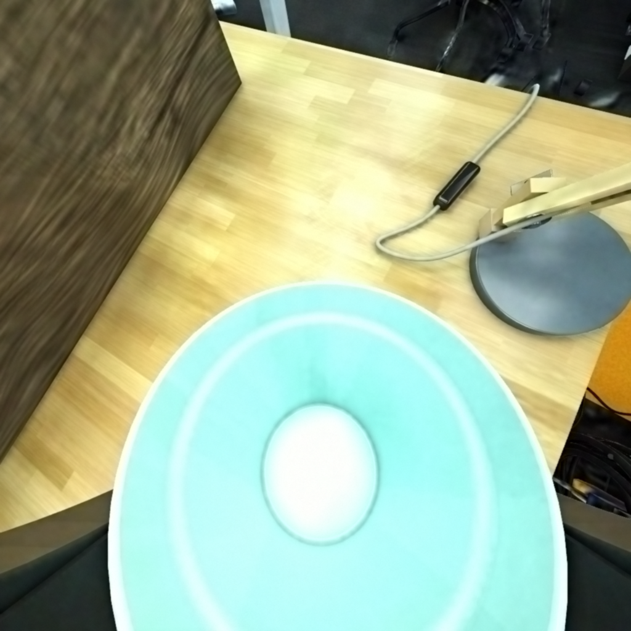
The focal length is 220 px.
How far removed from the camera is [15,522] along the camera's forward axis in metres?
0.260

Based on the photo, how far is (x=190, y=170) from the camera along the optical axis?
1.053 feet

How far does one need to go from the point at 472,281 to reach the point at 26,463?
0.575m

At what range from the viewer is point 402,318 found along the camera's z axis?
6.5cm

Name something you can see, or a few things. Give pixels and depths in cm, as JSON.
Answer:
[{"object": "desk lamp", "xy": [514, 262], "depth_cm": 22.9}]

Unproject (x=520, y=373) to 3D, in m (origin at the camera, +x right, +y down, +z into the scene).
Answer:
(0.207, 0.059, 0.222)

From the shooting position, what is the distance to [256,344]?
0.071 m

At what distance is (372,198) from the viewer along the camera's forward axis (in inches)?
10.90

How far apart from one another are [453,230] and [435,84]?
0.214 meters

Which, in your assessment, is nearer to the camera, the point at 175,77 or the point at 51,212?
the point at 51,212

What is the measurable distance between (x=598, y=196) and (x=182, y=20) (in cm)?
43.1

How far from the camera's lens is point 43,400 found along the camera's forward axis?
0.284 meters

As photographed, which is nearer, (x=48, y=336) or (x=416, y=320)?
(x=416, y=320)

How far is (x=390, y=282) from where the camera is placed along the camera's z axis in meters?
0.255

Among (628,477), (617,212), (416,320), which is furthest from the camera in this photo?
(628,477)

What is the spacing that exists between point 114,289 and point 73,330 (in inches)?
2.67

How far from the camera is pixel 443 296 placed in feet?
0.804

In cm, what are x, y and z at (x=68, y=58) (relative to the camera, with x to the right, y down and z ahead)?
(-21.3, -22.0, 18.9)
